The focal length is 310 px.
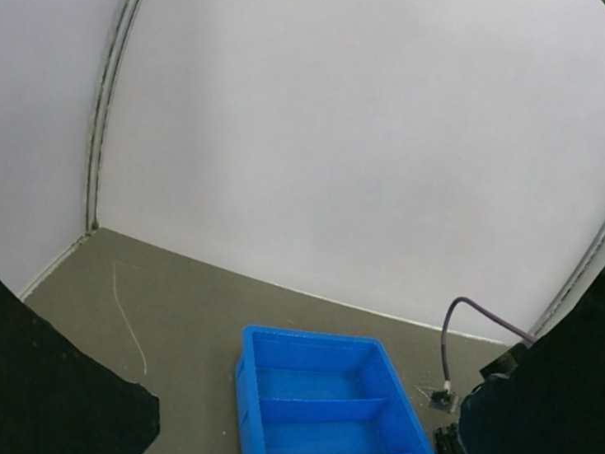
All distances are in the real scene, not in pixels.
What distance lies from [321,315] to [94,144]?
55.3 cm

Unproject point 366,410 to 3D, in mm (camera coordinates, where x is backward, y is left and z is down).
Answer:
(-352, -79, 239)

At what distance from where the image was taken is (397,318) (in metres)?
0.663

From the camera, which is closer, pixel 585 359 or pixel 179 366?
pixel 585 359

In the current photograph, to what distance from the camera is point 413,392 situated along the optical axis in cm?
45.1

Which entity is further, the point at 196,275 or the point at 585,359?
the point at 196,275

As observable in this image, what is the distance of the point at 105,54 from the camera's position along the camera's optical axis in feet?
1.430

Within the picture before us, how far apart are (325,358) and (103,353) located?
30.8 cm

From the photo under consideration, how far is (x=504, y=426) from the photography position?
4.4cm

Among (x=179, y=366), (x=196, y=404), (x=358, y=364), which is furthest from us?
(x=358, y=364)

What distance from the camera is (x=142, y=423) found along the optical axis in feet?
0.220

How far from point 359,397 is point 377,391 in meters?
0.039

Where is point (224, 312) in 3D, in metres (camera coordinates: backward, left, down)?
(-0.489, 0.130, 0.137)

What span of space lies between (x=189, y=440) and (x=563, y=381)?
0.369 m

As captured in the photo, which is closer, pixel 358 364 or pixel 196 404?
pixel 196 404

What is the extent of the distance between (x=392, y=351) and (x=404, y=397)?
0.695 ft

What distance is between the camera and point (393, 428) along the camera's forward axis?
1.064 feet

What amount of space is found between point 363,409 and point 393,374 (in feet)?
0.201

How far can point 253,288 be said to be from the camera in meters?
0.571

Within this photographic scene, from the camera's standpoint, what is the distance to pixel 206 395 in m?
0.342

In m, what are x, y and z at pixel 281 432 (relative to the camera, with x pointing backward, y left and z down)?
(-0.322, 0.032, 0.246)

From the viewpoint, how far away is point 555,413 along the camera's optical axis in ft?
0.099

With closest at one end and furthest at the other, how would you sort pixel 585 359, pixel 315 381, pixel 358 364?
pixel 585 359 → pixel 315 381 → pixel 358 364
